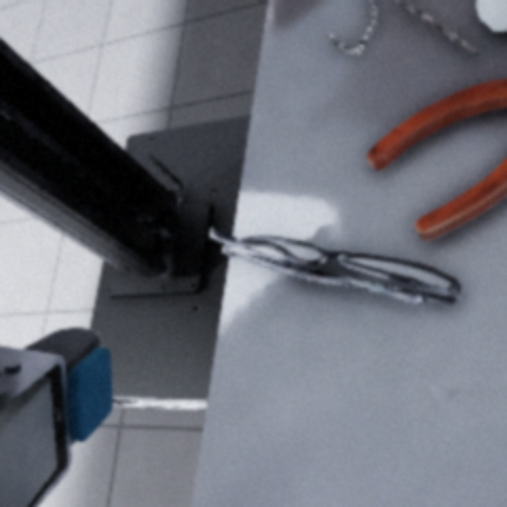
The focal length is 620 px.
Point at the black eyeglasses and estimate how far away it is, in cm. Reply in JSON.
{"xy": [271, 246], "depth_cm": 31.9}
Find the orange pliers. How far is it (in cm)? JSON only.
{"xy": [436, 224], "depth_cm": 31.0}
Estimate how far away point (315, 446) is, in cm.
30.9
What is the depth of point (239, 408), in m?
0.332
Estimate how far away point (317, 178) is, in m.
0.360
